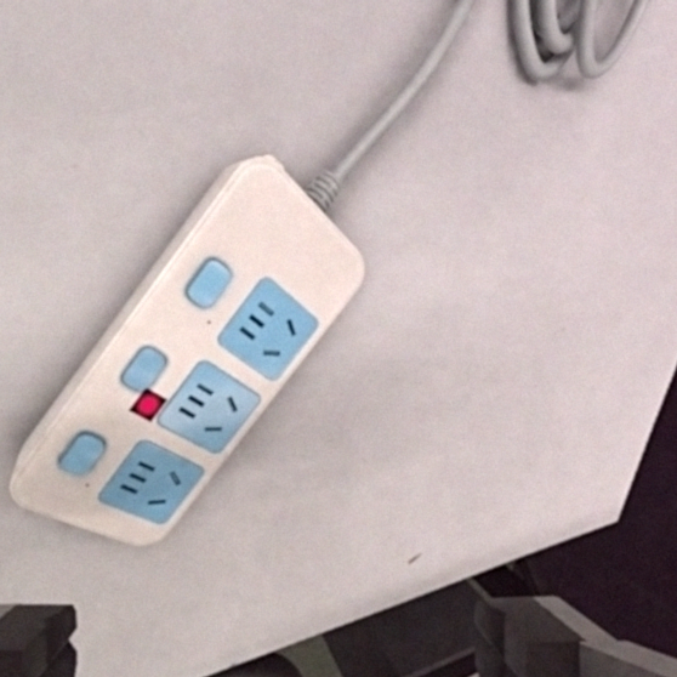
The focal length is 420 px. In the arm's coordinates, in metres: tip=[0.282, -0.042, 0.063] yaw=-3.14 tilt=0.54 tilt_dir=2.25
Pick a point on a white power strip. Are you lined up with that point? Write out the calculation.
White power strip: at (138, 392)
Going straight down, the gripper lands at: (187, 407)
Offset right in the picture ≈ -0.018 m
Offset up in the picture ≈ 0.009 m
Picture right, in the arm's axes = (cos(yaw), sin(yaw)) = (cos(-3.14), sin(-3.14)) = (-1.000, -0.002)
Picture up, in the arm's axes = (-sin(yaw), cos(yaw)) = (0.002, -1.000)
Move = offset right × picture right + offset up × picture up = -0.018 × (-1.000, -0.002) + 0.009 × (0.002, -1.000) = (0.018, -0.009) m
New position = tip + move = (0.282, -0.042) + (0.018, -0.009) = (0.300, -0.051) m
Length of the move = √(0.018² + (-0.009)²) = 0.02012 m
Lined up (within 0.02 m)? 0.02012 ≥ 0.02, so no
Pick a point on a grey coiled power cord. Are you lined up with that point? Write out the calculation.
Grey coiled power cord: at (584, 32)
Going straight down, the gripper lands at: (187, 407)
Offset right in the picture ≈ 0.195 m
Offset up in the picture ≈ 0.153 m
Picture right, in the arm's axes = (cos(yaw), sin(yaw)) = (cos(-3.14), sin(-3.14)) = (-1.000, -0.002)
Picture up, in the arm's axes = (-sin(yaw), cos(yaw)) = (0.002, -1.000)
Move = offset right × picture right + offset up × picture up = 0.195 × (-1.000, -0.002) + 0.153 × (0.002, -1.000) = (-0.195, -0.153) m
New position = tip + move = (0.282, -0.042) + (-0.195, -0.153) = (0.087, -0.195) m
Length of the move = √((-0.195)² + (-0.153)²) = 0.248 m
Lined up (within 0.02 m)? 0.248 ≥ 0.02, so no
